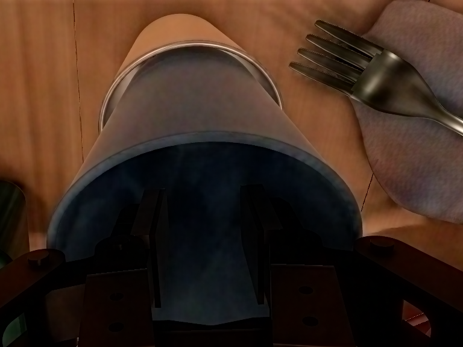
sideways alignment to the steel fork @ column 400, row 82:
Right by 8.8 centimetres
jaw tips to the steel fork @ column 400, row 82 forward along the gripper's axis:
7.8 centimetres
the steel fork @ column 400, row 82 up/down from approach axis (gripper frame):
Up by 3.3 centimetres
